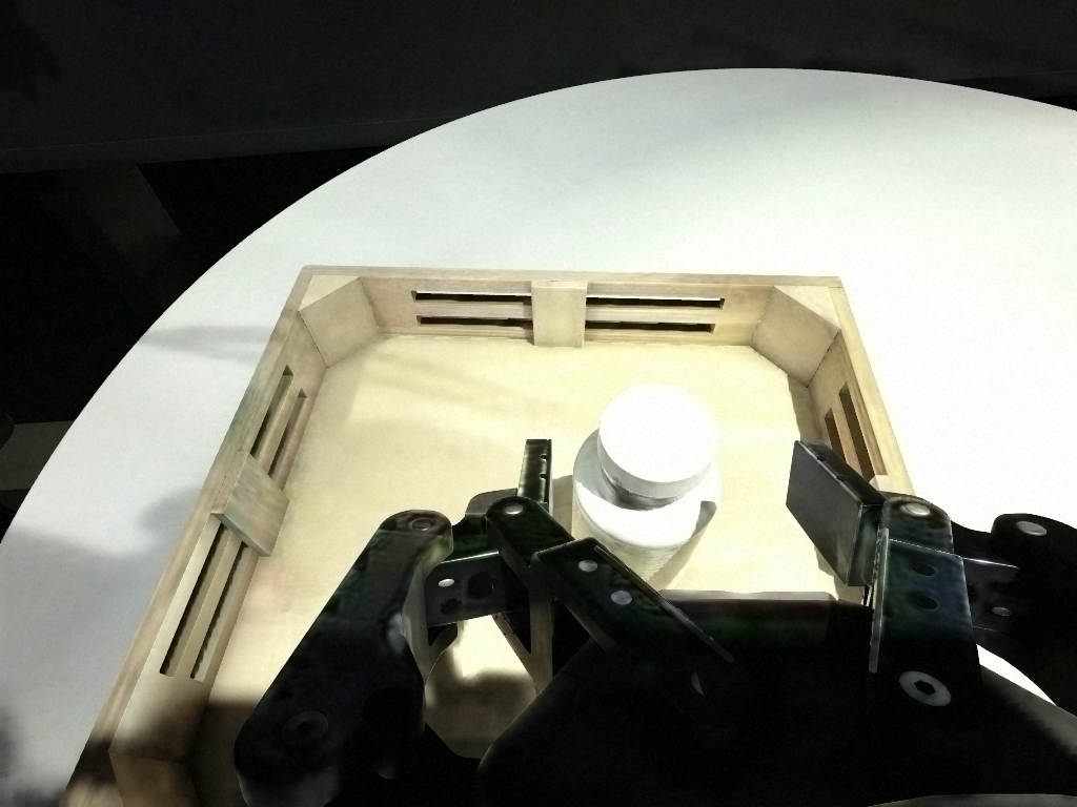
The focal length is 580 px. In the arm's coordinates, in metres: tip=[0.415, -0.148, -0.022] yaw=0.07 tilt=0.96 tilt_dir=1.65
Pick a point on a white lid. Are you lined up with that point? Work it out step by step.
White lid: pixel (650, 446)
Spot straight below the gripper: (649, 517)
Gap right in the image ≈ -0.002 m
Gap up in the image ≈ 0.014 m
Image right, in the arm's axes = (cos(yaw), sin(yaw)) = (cos(0.07), sin(0.07)) = (0.998, 0.070)
Image up, in the arm's axes = (-sin(yaw), cos(yaw)) = (-0.070, 0.998)
Move = gap right · image right + gap up · image up = -0.002 · (0.998, 0.070) + 0.014 · (-0.070, 0.998) = (-0.003, 0.014) m
Target = tip + move = (0.415, -0.148) + (-0.003, 0.014) = (0.412, -0.134) m
Length of the move = √((-0.003)² + 0.014²) = 0.014 m
Lined up (within 0.02 m)? 0.014 < 0.02, so yes
